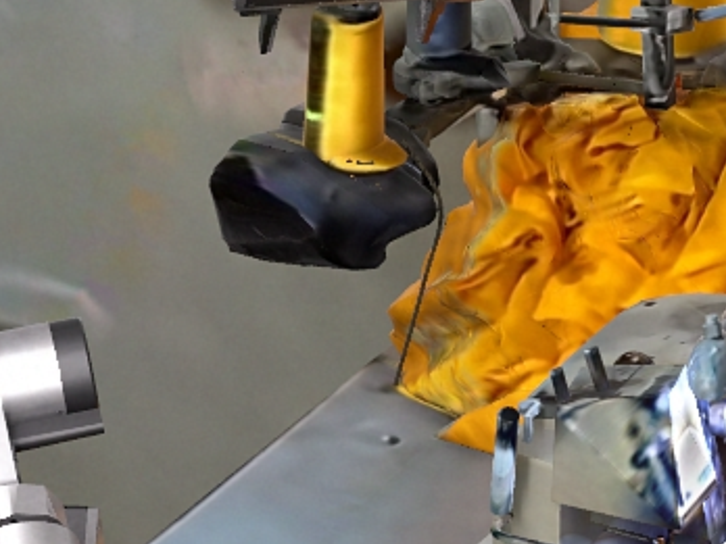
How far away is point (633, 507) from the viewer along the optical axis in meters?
3.418

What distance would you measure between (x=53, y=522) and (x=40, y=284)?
1799 millimetres

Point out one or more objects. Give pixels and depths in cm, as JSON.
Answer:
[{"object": "yellow thread cone", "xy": [349, 42], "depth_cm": 356.2}, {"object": "thread stand", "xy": [522, 59], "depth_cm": 376.5}, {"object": "grey gooseneck lamp", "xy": [706, 363], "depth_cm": 336.1}]

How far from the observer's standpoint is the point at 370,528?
12.215ft

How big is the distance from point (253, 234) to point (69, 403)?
0.725 metres

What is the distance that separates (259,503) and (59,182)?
85.4cm

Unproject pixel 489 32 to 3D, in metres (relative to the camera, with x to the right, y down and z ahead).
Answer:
(0.082, -0.156, 3.751)

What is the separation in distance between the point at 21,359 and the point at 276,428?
66.42 inches

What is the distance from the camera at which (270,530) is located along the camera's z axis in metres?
3.721

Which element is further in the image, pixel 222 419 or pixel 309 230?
pixel 222 419

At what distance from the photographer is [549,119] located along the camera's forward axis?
381.7 centimetres

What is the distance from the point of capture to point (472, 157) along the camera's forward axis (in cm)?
383.0

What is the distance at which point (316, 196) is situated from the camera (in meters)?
3.568

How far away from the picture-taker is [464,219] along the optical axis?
3.851 metres

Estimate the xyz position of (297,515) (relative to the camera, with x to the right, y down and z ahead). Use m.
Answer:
(-0.043, 0.158, 3.738)

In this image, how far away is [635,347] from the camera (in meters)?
3.527

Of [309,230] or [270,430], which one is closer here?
[309,230]
